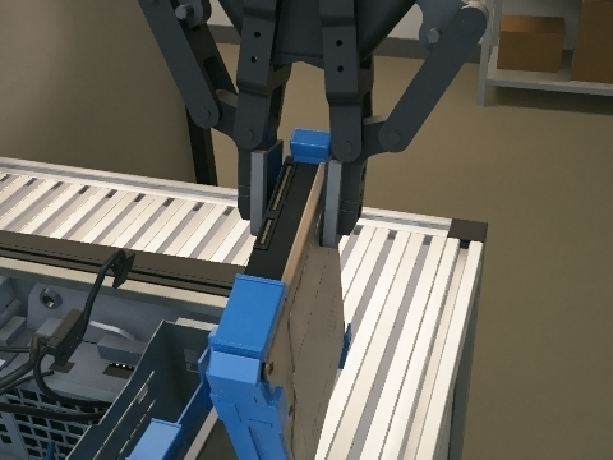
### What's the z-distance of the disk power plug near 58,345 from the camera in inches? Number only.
14.5

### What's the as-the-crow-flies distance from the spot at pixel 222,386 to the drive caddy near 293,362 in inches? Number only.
1.7

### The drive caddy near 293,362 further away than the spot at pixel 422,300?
No

